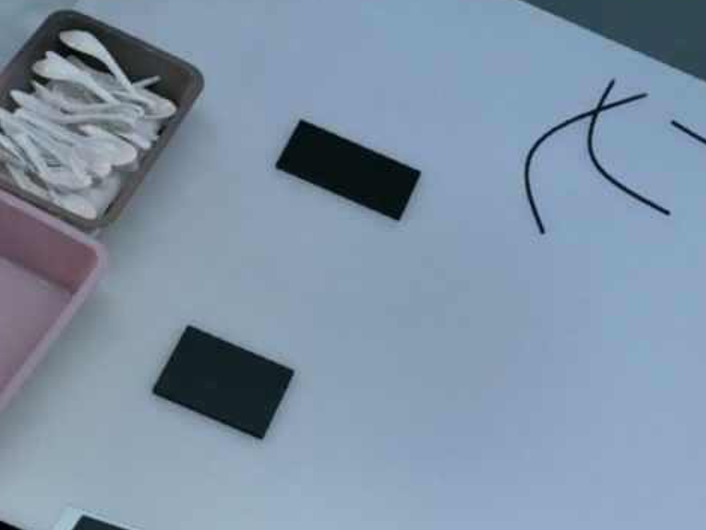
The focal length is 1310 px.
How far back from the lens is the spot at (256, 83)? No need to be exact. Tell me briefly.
Roughly 1.9 m.
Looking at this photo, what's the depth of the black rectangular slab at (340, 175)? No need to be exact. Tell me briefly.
Roughly 1.9 m.
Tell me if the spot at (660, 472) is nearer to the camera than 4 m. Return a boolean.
True
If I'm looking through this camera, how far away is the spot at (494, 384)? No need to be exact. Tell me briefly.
Close to 1.7 m.
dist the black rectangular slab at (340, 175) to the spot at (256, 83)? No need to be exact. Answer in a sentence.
My estimate is 0.2 m.
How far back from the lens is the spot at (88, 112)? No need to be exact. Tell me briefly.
1.8 m or so.
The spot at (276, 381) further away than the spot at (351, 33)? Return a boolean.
False
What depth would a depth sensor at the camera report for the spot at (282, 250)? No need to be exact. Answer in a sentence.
Its depth is about 1.8 m.
